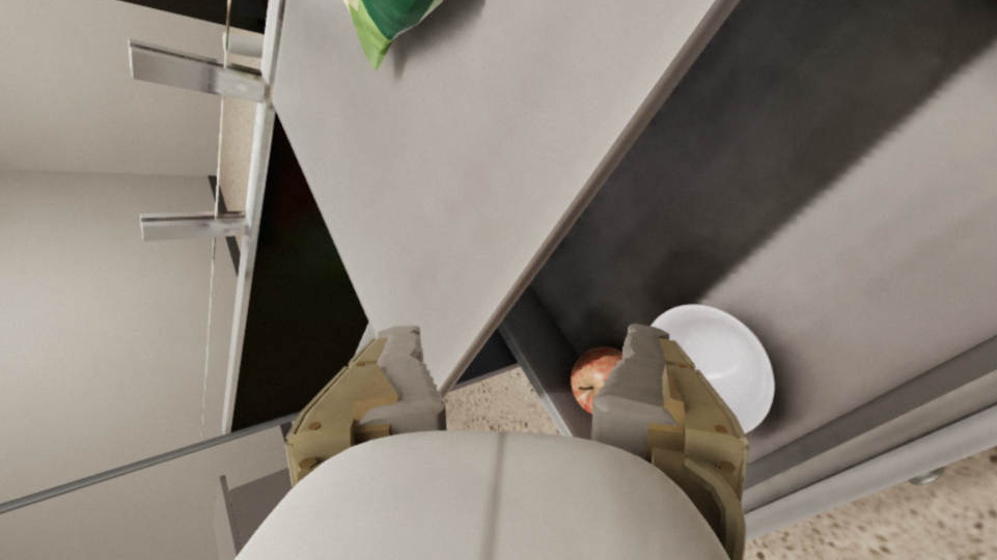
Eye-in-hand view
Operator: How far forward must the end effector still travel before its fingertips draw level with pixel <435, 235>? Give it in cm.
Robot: 22.3 cm
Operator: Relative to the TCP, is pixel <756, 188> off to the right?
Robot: yes
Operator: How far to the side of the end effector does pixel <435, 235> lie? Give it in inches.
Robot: left: 3.4 in
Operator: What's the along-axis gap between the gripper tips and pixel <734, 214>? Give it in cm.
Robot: 25.4 cm
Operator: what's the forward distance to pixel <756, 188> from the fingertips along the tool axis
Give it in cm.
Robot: 24.3 cm
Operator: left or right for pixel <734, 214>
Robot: right
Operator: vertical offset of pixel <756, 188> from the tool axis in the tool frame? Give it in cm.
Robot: up: 4.7 cm
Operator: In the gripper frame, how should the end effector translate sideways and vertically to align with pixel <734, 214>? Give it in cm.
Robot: right: 20.3 cm; up: 2.1 cm
